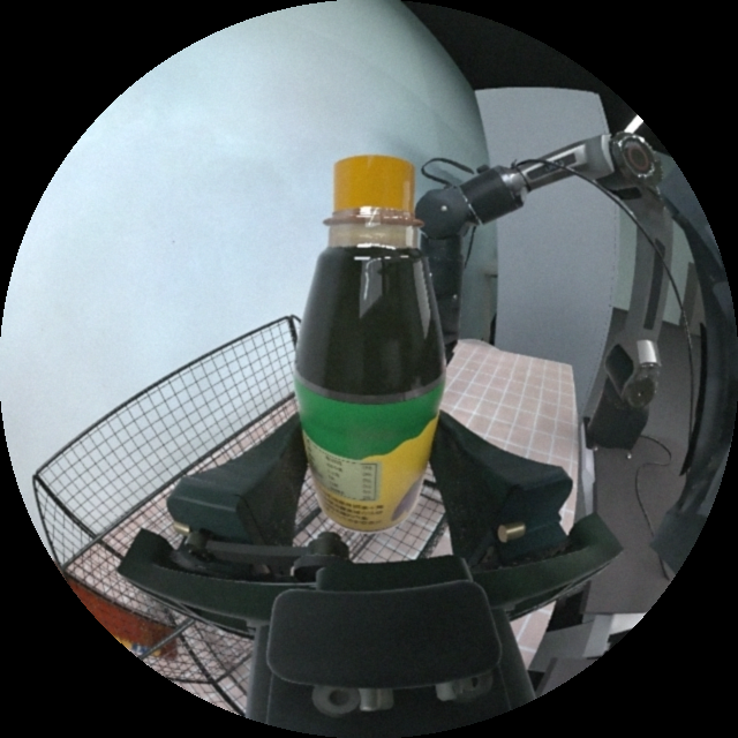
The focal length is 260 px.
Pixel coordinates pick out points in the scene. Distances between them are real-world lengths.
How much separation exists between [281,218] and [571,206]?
886 mm

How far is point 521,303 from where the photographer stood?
2.681ft

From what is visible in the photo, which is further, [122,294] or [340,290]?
[122,294]

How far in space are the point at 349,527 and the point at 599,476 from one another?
1.204 feet

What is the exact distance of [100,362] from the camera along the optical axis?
0.775 ft

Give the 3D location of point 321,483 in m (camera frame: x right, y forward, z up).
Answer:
(-0.020, 0.097, -0.047)

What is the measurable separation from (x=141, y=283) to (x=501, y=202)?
0.506 m

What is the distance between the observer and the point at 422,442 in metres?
0.084

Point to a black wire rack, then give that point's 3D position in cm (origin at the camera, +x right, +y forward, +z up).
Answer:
(106,416), at (-23.1, 13.6, -4.2)

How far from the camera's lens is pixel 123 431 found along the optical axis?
278 mm

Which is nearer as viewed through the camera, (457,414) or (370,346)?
(370,346)

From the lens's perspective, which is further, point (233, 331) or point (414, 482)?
point (233, 331)

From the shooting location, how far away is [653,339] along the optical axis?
179 millimetres

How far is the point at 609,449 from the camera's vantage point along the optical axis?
0.860ft

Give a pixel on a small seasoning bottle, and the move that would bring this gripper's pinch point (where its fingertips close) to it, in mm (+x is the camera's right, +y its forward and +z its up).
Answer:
(377, 277), offset (3, -57, 52)

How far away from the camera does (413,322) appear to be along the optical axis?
6.6cm

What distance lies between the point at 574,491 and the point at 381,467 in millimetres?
363

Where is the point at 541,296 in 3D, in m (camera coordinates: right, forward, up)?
(0.628, 0.757, 0.263)

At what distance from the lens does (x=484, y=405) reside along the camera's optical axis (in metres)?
0.454
